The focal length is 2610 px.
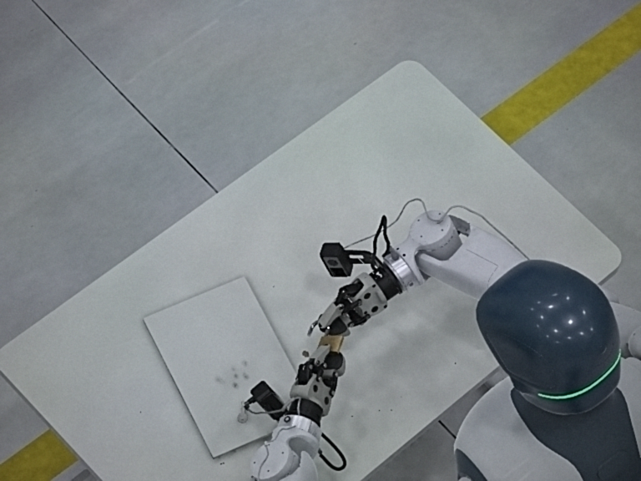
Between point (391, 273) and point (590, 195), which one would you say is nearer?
point (391, 273)

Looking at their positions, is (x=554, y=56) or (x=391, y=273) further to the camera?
(x=554, y=56)

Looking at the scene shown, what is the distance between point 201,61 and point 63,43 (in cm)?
30.2

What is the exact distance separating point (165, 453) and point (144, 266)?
1.211ft

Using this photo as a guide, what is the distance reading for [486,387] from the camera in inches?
207.67

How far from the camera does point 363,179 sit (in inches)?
188.78

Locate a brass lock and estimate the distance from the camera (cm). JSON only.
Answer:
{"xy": [336, 347], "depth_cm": 444.6}

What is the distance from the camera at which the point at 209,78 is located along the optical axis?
5617 mm

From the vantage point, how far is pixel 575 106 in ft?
18.386

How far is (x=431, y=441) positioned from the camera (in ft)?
17.105

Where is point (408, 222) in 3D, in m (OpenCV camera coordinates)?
(0.160, -0.033, 4.753)

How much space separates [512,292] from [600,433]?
0.279m

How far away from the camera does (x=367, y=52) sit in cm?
565.9

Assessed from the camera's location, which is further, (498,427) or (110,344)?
(110,344)

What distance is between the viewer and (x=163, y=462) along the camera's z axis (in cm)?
451.1

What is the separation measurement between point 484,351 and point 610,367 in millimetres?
897

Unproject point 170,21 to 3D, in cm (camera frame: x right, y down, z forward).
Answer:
(-32.7, -47.8, 568.6)

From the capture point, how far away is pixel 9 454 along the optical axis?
5178 millimetres
